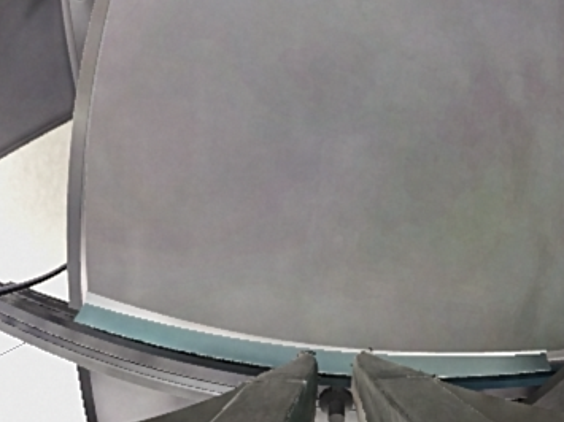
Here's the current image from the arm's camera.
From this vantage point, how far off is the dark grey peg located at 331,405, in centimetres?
8.1 centimetres.

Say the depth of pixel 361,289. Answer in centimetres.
15.9 centimetres.

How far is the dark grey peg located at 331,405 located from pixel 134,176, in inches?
4.9 inches.

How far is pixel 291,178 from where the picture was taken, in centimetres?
15.5 centimetres.

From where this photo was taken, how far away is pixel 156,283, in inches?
6.6 inches.

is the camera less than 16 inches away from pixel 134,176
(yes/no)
Yes.

